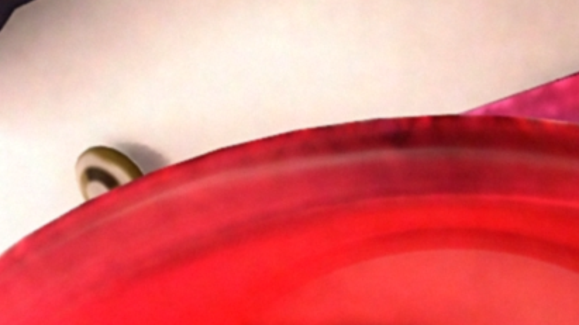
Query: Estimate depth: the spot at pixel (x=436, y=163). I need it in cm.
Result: 5.1 centimetres
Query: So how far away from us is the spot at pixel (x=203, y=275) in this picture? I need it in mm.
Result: 81 millimetres
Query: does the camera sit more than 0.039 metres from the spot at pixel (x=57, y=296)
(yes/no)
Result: yes
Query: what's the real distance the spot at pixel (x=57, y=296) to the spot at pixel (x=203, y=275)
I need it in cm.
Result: 2.3 centimetres
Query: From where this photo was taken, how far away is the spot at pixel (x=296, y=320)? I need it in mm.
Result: 107 millimetres
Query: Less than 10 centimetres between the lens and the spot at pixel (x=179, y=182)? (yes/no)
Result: yes
